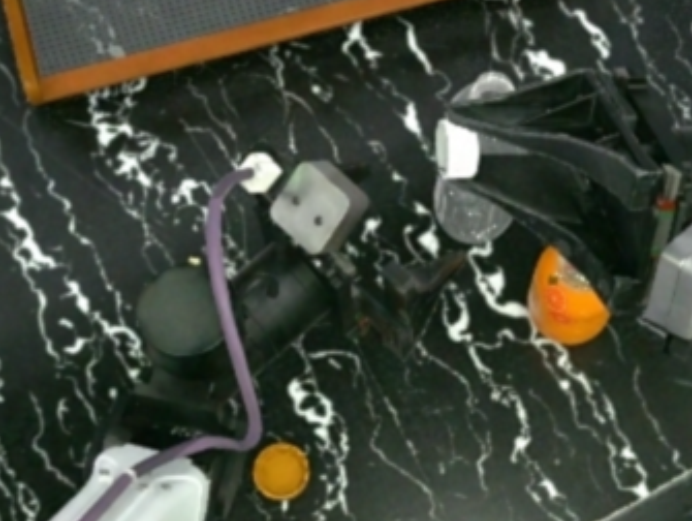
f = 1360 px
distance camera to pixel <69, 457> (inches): 41.1
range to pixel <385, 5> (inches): 45.2
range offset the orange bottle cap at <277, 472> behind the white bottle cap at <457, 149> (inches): 13.8
